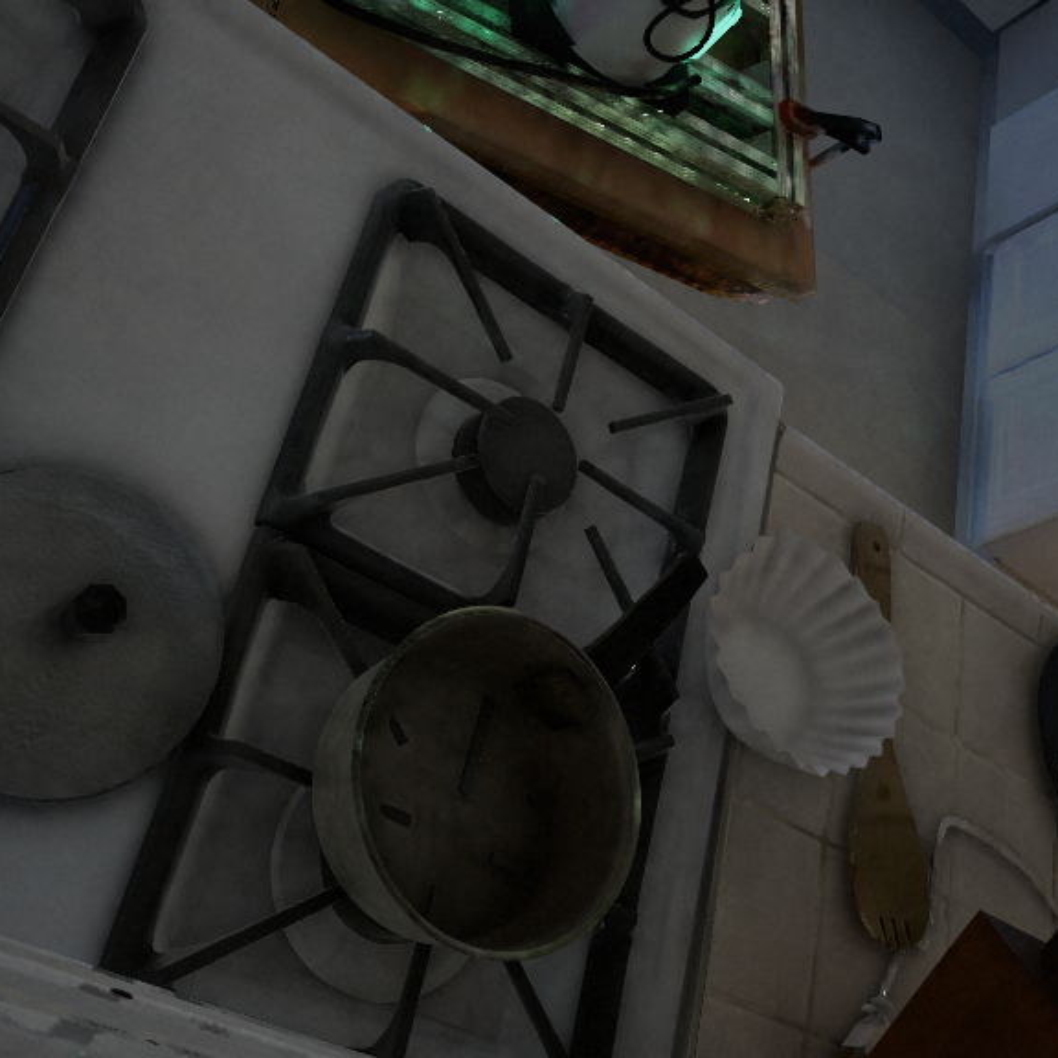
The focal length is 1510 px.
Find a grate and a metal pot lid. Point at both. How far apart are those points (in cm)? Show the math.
Grate: at (342, 592), depth ≈ 73.5 cm
Metal pot lid: at (59, 643), depth ≈ 61.7 cm
Difference in the image plane ≈ 9.4 cm
Depth difference = 73.5 - 61.7 = 11.8 cm
Total distance = sqrt(difference in the image plane^2 + depth difference^2) = sqrt(9.4^2 + 11.8^2) = 15.1 cm
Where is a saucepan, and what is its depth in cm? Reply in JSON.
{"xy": [456, 658], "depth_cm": 73.4}
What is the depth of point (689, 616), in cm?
89.7
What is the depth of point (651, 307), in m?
0.946
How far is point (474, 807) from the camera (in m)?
0.729
